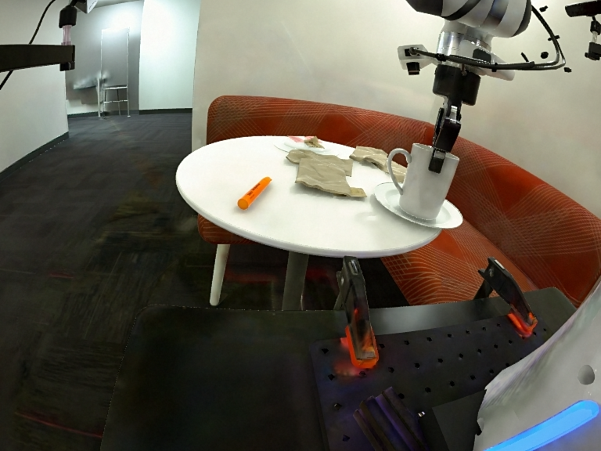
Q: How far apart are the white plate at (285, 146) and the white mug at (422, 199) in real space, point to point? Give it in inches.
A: 16.4
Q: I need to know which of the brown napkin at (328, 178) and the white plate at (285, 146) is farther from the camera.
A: white plate
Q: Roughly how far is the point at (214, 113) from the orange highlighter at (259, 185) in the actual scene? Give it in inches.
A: 37.9
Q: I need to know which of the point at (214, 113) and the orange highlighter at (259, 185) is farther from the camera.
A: point at (214, 113)
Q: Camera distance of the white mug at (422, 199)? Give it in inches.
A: 18.7
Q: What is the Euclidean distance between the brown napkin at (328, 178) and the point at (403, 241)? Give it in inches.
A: 9.4
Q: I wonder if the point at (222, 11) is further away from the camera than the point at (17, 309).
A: Yes
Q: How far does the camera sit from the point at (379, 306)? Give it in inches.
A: 52.8
